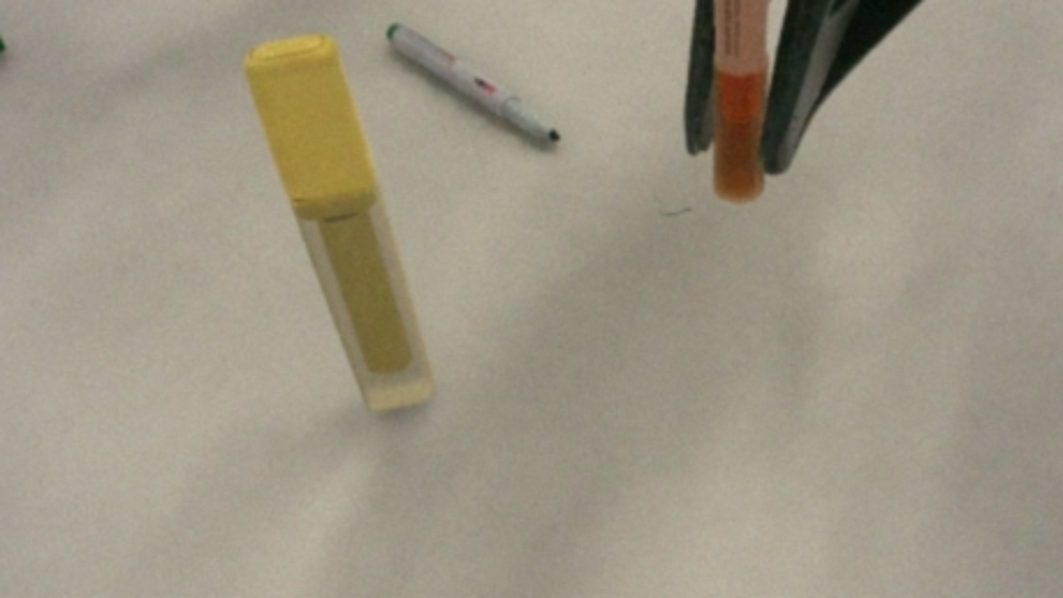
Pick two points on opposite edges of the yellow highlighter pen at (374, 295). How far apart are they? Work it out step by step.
Physical size ≈ 2.3 cm
Endpoints: (329, 309), (407, 286)
Apparent size = sqrt((407 - 329)^2 + (309 - 286)^2) = 81 px
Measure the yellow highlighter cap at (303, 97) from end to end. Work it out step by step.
Physical size ≈ 4.1 cm
Endpoints: (284, 39), (334, 194)
Apparent size = sqrt((334 - 284)^2 + (194 - 39)^2) = 163 px
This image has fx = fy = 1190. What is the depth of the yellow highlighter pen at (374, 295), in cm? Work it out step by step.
Distance = focal length * physical size / apparent size = 1190 * 2.3 / 81 = 33.8 cm
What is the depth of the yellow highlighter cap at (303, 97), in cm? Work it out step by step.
Distance = focal length * physical size / apparent size = 1190 * 4.1 / 163 = 29.9 cm
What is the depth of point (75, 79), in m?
0.57
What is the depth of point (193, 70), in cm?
56.0
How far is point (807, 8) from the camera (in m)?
0.26
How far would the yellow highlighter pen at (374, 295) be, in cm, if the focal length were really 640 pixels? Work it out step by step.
Distance = focal length * physical size / apparent size = 640 * 2.3 / 81 = 18.2 cm
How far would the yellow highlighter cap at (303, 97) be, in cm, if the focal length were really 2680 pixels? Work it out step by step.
Distance = focal length * physical size / apparent size = 2680 * 4.1 / 163 = 67.4 cm
